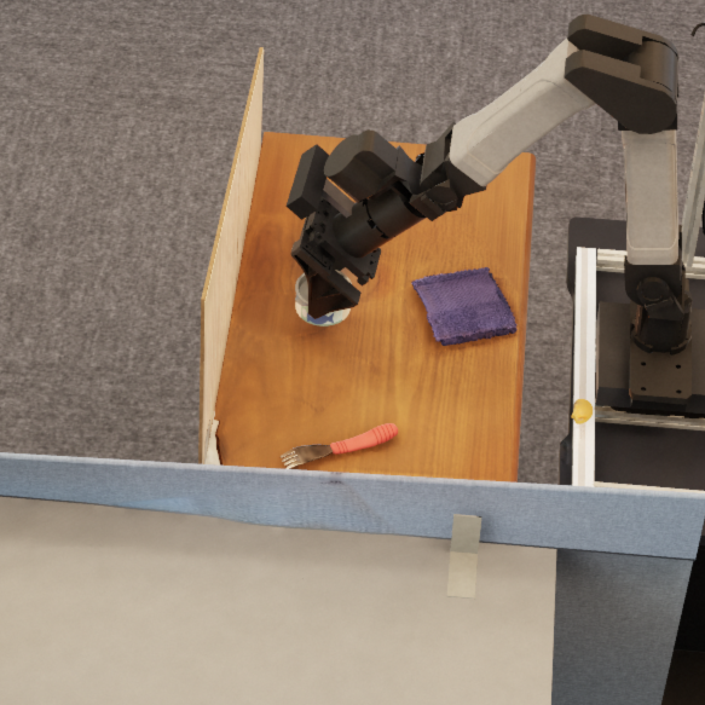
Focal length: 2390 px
### Is the red fork at column 371, row 440 more than 170 centimetres from where the picture was taken?
a: No b: Yes
b

### Is the separation between the purple folded towel at column 474, row 301 and the camera under 200 centimetres?
a: Yes b: No
b

### Tell me how far it is between the red fork at column 371, row 440 and the purple folded towel at column 474, row 301.
a: 25 centimetres b: 5 centimetres c: 12 centimetres
a

### I'd like the distance from the camera to pixel column 461, row 577.
a: 518 centimetres b: 255 centimetres c: 1050 centimetres
b

### Tell me how far into the scene pixel column 50, row 674 sits, measured from the camera.
a: 428 centimetres b: 245 centimetres
b

